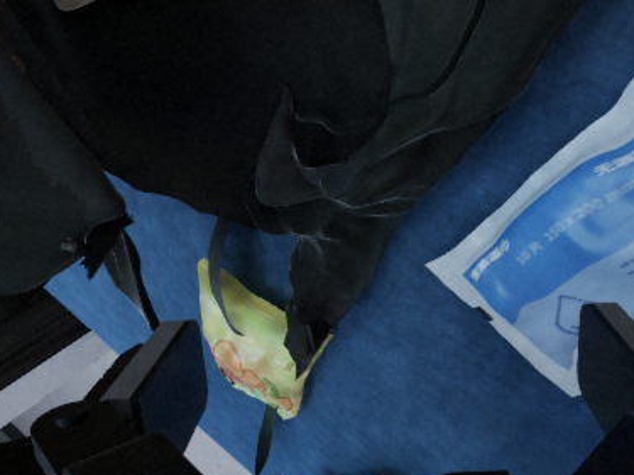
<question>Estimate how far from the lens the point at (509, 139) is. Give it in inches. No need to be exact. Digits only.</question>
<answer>9</answer>
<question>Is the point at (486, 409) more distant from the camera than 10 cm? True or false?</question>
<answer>true</answer>
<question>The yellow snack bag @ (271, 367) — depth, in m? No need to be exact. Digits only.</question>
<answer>0.39</answer>
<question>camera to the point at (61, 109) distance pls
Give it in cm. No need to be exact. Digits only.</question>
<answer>20</answer>
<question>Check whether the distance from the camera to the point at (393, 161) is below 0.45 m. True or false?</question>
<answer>true</answer>
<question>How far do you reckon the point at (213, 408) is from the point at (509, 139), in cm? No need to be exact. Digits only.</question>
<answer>39</answer>
